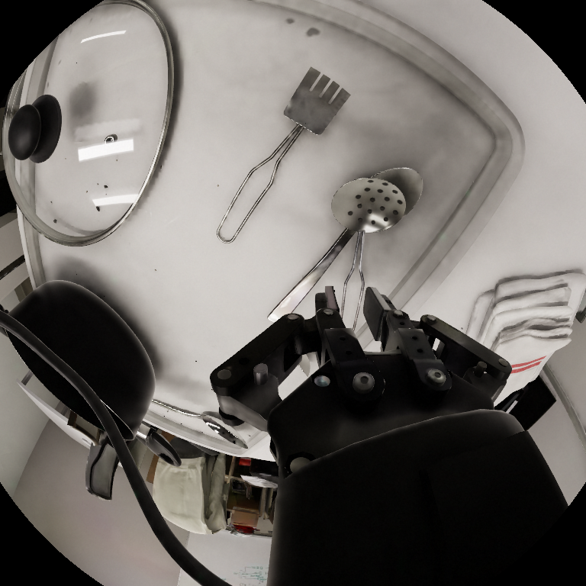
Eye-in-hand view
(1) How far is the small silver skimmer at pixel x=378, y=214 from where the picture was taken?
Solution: 15.3 cm
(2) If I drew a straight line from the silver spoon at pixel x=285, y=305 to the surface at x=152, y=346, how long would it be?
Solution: 19.3 cm
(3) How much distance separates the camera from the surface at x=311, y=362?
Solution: 25.3 cm
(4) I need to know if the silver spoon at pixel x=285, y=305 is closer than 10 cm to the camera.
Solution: No
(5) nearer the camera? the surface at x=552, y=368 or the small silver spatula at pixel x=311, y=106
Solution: The small silver spatula at pixel x=311, y=106
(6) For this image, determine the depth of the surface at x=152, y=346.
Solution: 26.9 cm
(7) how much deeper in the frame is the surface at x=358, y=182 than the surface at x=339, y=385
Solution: 5.6 cm
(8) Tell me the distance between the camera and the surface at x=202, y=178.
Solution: 15.2 cm
